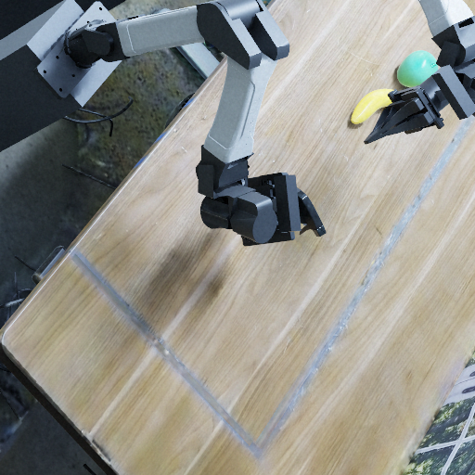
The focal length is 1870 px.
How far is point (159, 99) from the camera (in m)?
4.39
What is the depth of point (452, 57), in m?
3.15
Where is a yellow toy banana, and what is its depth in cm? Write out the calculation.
Position in the image: (362, 110)
Edge pixels: (365, 95), (375, 111)
Span in pixels = sqrt((375 - 365)**2 + (111 - 95)**2) = 19 px
True span ~ 3.5 cm
Distance from the camera = focal length * true span / span in pixels = 1870 * 3.5 / 19 = 344.5 cm
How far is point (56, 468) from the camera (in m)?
3.95
